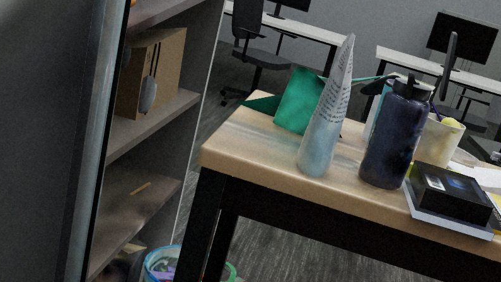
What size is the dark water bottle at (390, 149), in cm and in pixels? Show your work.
Physical size ≈ 17.6 cm
Edge pixels: (377, 187), (408, 99)
Size in the image = √((408 - 377)² + (187 - 99)²) = 93 px
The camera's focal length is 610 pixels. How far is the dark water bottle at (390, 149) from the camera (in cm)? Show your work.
Depth = focal length · physical size / size in the image = 610 · 17.6 / 93 = 115.4 cm
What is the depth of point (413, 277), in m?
3.253
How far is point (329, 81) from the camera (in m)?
1.131
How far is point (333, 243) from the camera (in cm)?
116.6
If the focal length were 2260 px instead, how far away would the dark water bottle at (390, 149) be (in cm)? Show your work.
Depth = focal length · physical size / size in the image = 2260 · 17.6 / 93 = 427.7 cm
